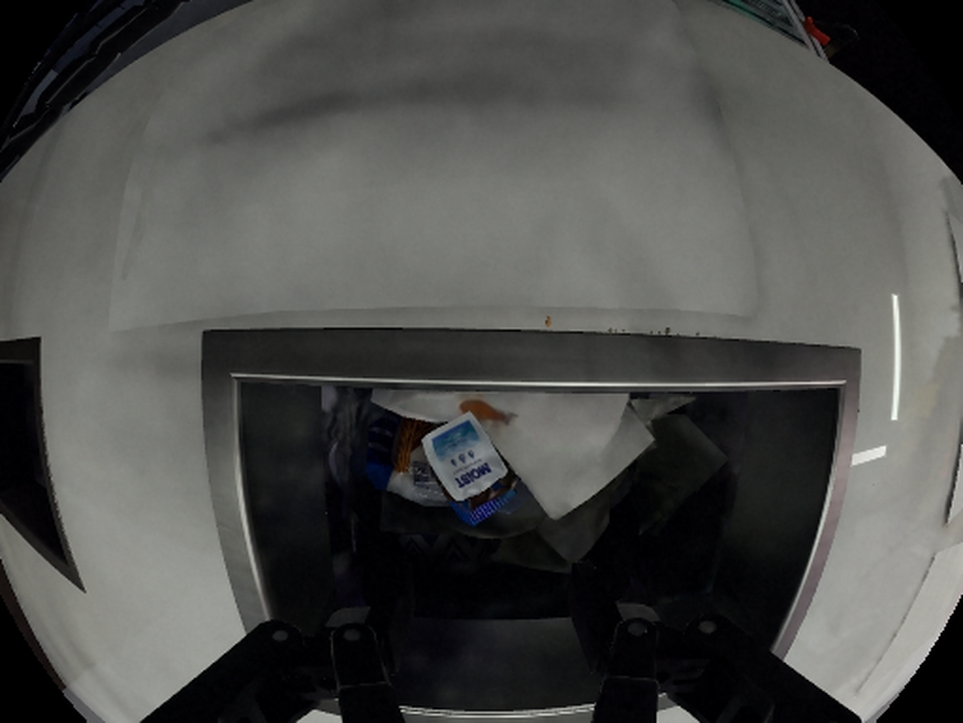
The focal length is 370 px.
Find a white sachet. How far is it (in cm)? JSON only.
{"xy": [444, 449], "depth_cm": 25.6}
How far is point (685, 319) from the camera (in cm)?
11.1
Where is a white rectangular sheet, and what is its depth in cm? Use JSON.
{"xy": [565, 100], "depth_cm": 10.7}
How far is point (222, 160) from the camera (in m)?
0.110
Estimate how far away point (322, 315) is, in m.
0.112
